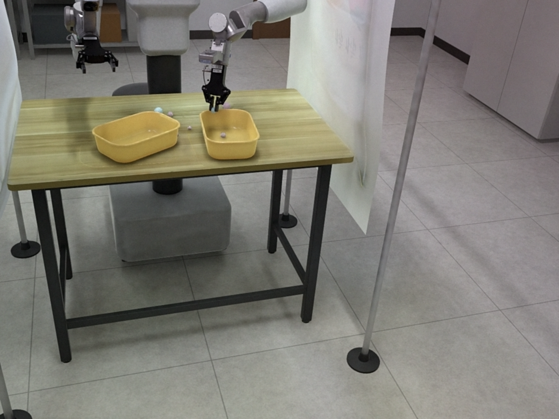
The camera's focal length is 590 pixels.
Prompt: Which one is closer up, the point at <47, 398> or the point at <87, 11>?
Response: The nearer one is the point at <87, 11>.

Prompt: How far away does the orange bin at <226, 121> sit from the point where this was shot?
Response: It's 6.5 ft away.

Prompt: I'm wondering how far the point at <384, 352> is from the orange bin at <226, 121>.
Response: Somewhere around 3.3 ft.

